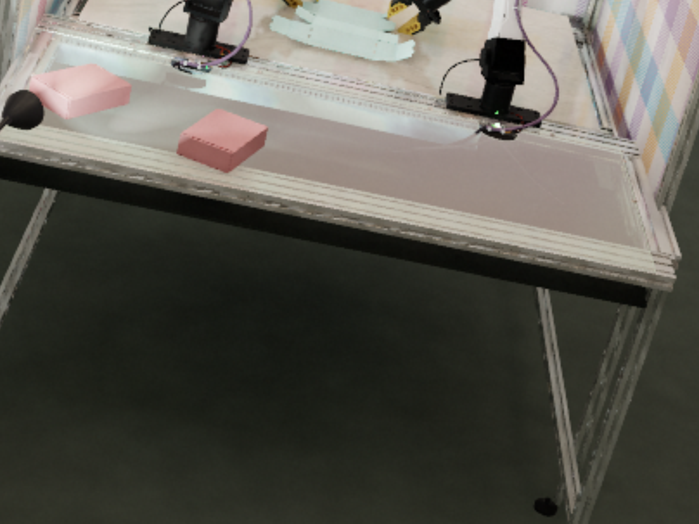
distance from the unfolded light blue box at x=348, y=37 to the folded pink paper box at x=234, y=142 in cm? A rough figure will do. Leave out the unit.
77
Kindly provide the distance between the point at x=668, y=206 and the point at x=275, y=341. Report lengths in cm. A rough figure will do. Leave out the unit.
111
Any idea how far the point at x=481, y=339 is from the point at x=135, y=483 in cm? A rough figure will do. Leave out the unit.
110
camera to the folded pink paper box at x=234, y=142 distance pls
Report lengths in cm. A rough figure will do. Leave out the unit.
282
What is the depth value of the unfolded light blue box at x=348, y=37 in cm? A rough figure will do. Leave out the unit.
350
